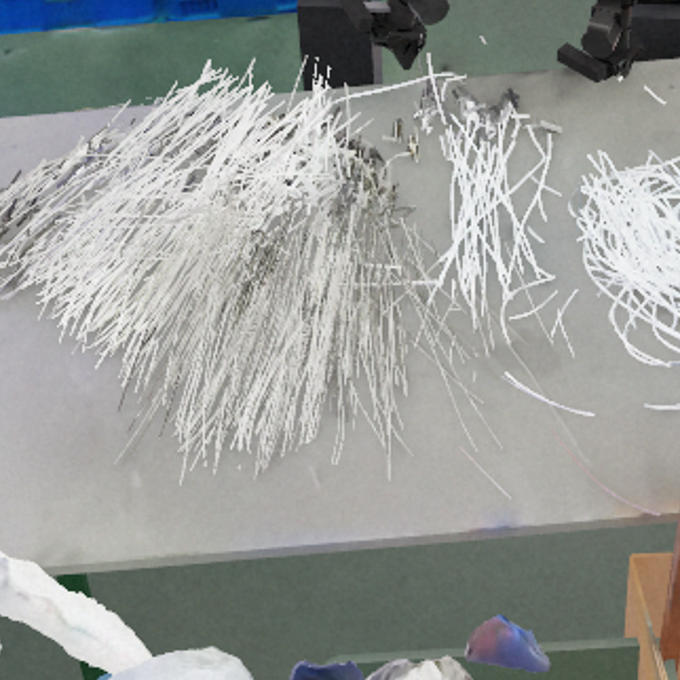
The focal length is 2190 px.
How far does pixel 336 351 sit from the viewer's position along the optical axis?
11.494ft

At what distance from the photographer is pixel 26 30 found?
17.098 ft

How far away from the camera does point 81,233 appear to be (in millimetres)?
3655

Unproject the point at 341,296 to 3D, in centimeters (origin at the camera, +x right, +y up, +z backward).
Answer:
(0.2, 7.0, -353.5)

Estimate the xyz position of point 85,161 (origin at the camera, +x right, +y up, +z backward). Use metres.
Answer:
(-0.433, 0.303, -3.705)

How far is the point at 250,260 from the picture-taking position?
3.643m

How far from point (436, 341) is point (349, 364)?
0.148 metres

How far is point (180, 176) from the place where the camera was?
367.1cm

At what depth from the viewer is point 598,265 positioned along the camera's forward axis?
11.954 feet

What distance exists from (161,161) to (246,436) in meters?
0.531

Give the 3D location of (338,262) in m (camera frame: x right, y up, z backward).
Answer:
(-0.002, 0.126, -3.570)

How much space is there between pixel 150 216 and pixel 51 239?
17.5 centimetres

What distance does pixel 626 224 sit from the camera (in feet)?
12.134

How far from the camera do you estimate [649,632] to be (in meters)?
3.304

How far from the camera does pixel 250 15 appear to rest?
5185mm
